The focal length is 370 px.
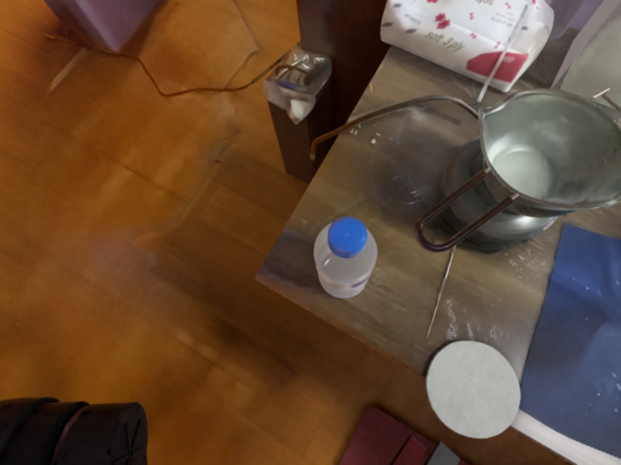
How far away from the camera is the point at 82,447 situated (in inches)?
8.75

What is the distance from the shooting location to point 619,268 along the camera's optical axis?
1.469 feet

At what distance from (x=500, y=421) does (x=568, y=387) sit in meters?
0.087

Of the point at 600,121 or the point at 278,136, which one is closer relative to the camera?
the point at 600,121

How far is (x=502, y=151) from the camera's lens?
0.411 m

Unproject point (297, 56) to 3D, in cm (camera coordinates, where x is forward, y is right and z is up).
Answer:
(93.0, -3.3, 44.1)

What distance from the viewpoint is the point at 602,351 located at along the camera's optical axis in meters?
0.421

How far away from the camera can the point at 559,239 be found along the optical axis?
0.463 meters

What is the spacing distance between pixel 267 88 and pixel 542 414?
84.7cm

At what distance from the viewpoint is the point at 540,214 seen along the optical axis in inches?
14.06

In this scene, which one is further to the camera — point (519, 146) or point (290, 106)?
point (290, 106)

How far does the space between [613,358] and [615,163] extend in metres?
0.225

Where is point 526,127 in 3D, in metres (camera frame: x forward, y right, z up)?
(0.400, 0.233, 0.113)

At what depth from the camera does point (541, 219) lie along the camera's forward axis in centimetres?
41.0

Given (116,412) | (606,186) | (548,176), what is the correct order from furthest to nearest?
1. (548,176)
2. (606,186)
3. (116,412)

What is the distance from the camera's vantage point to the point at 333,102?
1065mm

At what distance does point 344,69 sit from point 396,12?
0.420 metres

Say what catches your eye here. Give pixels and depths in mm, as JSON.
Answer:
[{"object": "metal melting pot", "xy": [521, 151], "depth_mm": 413}, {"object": "white disc", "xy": [475, 400], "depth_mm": 409}, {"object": "crumpled clear packet", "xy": [297, 90], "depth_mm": 828}]
